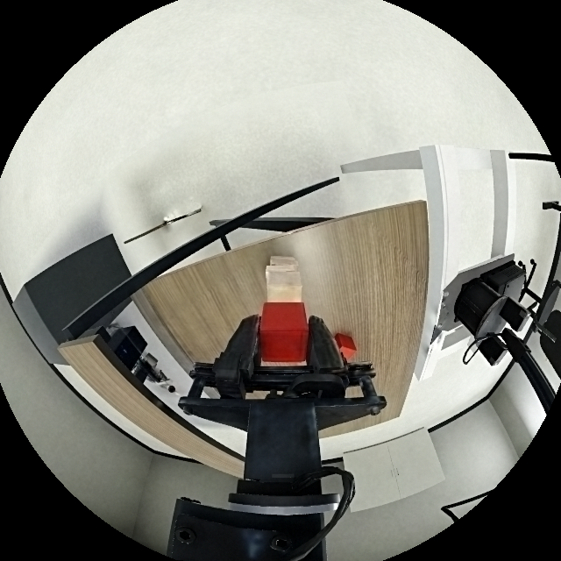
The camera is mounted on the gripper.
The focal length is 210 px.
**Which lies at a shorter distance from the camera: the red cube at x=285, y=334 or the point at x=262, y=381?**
point at x=262, y=381

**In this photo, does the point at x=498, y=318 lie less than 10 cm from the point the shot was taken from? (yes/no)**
No

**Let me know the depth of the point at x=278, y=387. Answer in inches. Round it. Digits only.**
4

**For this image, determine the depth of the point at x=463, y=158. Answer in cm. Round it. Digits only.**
20

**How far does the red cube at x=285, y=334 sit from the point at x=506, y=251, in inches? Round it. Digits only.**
19

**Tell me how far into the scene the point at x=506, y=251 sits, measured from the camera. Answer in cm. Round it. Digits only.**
23

